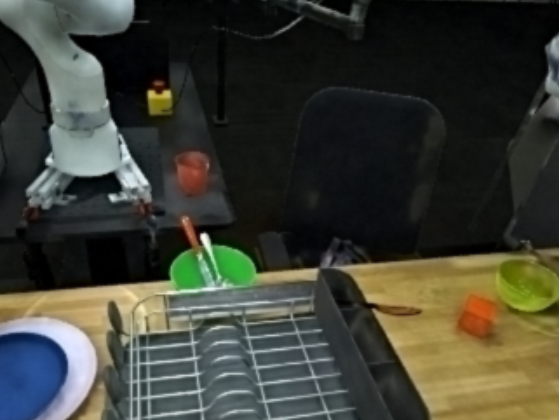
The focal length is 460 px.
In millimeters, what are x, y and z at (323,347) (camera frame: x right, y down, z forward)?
(70, 229, 758)

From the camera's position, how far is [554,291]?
94.6 cm

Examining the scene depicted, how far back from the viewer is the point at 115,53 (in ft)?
4.953

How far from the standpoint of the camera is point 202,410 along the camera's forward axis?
0.617m

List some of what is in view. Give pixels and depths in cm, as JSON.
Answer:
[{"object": "cutlery caddy", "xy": [394, 392], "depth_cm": 61.5}]

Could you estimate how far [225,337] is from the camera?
763mm

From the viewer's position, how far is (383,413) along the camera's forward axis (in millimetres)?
546

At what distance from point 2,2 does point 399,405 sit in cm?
91.9

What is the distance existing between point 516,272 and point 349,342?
1.749 feet

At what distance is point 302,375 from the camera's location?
70.9 cm

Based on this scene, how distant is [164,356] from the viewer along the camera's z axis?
72.2 centimetres

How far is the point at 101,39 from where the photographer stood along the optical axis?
146.5cm

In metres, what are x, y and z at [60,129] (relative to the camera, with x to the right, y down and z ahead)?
(-0.463, -0.167, 0.959)
